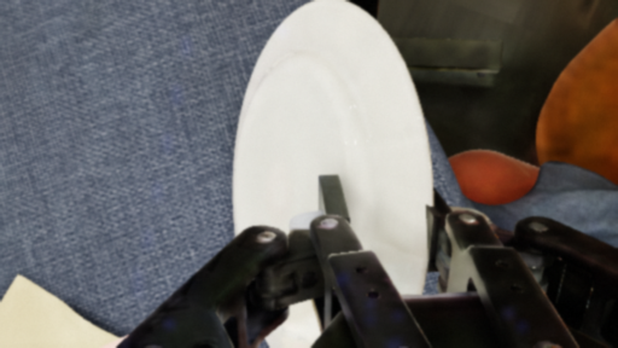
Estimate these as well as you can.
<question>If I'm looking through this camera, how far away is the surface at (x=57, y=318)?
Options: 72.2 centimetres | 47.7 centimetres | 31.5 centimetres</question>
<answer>31.5 centimetres</answer>
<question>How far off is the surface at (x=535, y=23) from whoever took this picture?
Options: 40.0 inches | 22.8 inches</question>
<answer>40.0 inches</answer>
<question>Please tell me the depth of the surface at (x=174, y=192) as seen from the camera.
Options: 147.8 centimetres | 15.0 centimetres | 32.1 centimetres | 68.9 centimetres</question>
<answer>32.1 centimetres</answer>
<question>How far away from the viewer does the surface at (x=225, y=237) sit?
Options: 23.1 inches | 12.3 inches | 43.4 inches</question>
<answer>12.3 inches</answer>
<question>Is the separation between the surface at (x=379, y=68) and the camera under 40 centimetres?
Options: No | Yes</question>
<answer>Yes</answer>
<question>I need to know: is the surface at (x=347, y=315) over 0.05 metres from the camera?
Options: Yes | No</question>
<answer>Yes</answer>
